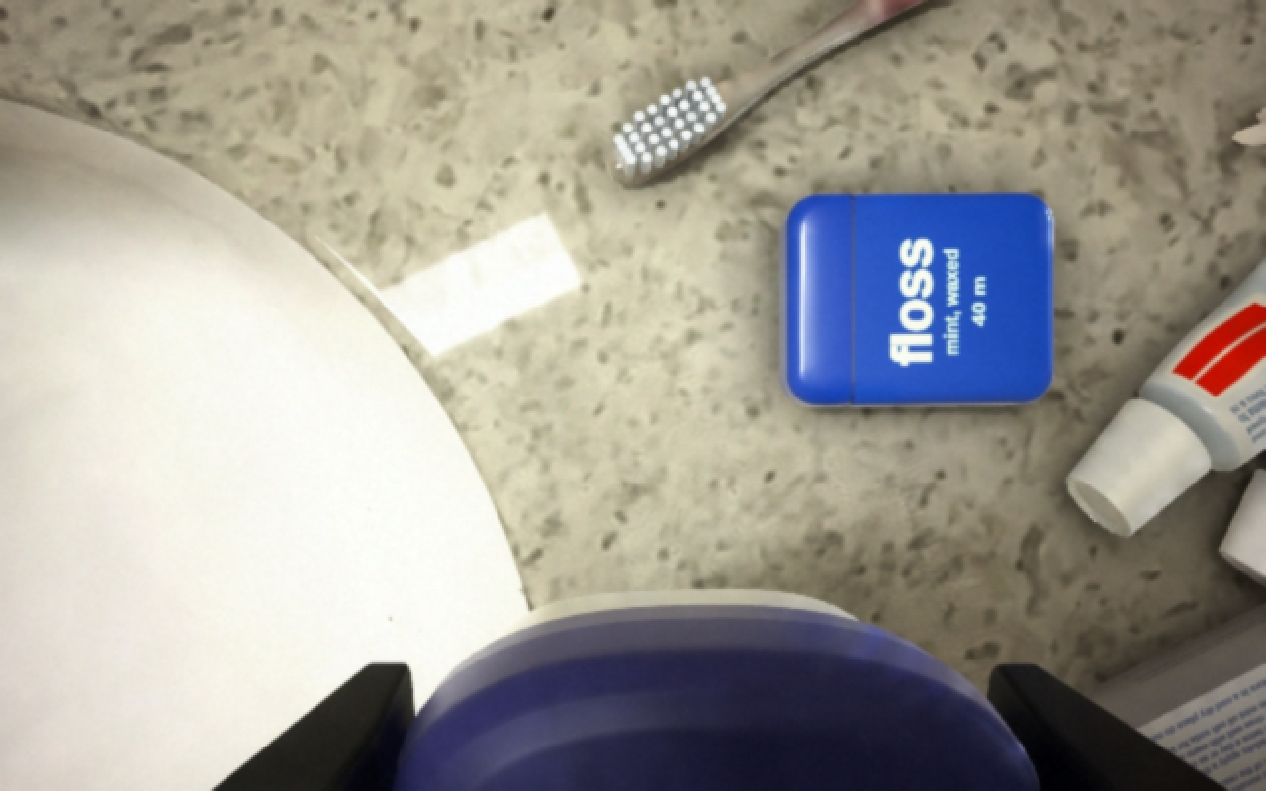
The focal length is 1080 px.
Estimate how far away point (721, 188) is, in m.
0.225
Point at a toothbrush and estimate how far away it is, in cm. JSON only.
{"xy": [695, 115], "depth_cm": 20.9}
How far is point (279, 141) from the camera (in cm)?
22.5
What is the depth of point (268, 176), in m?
0.224
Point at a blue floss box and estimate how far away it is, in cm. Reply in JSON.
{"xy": [871, 289], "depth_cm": 20.8}
